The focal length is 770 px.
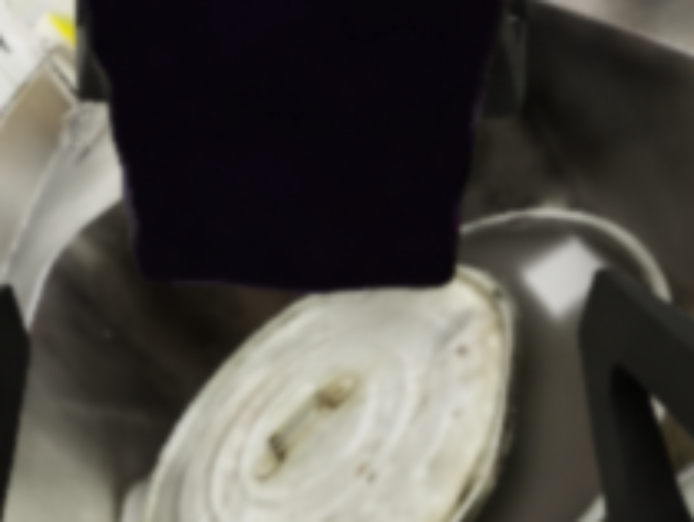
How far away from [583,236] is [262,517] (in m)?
0.322

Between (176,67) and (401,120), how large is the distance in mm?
36

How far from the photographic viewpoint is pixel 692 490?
21.0 cm

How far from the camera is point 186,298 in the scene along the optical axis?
0.853 meters

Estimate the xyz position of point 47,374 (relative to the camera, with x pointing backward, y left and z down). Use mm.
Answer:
(-643, 266, 104)

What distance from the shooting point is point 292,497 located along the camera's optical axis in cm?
53.0

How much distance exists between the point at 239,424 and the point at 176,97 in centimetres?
56.1

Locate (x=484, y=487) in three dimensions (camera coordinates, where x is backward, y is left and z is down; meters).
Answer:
(-0.434, -0.081, 0.134)

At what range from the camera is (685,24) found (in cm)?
40.5

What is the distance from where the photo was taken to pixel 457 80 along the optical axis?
0.365 feet

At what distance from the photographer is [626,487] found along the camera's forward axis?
0.097 m

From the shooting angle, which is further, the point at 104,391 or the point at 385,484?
the point at 104,391

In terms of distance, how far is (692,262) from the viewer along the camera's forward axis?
1.929ft

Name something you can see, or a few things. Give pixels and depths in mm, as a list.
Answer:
- purple sponge (305, 147): 122 mm

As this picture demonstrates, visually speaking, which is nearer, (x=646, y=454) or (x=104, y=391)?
(x=646, y=454)

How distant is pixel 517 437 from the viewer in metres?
0.473

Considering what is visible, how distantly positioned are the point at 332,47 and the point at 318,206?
0.115ft
